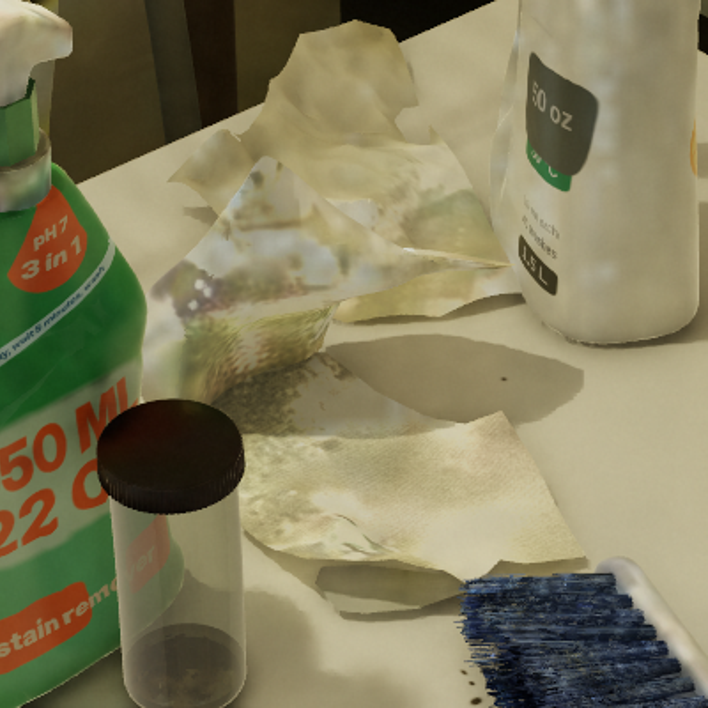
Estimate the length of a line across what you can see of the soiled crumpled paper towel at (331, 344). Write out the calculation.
True size: about 17.1 cm
Edges: (288, 168), (396, 610)
Size in the image = sqrt((396 - 288)^2 + (610 - 168)^2) = 455 px
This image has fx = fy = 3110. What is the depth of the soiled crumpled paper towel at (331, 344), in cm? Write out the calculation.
Distance from the camera = focal length * true size / size in the image = 3110 * 17.1 / 455 = 116.9 cm
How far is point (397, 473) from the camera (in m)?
1.20
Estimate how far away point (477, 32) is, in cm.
146.4
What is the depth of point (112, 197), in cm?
136.6
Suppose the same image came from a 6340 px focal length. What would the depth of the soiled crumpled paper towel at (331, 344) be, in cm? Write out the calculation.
Distance from the camera = focal length * true size / size in the image = 6340 * 17.1 / 455 = 238.3 cm
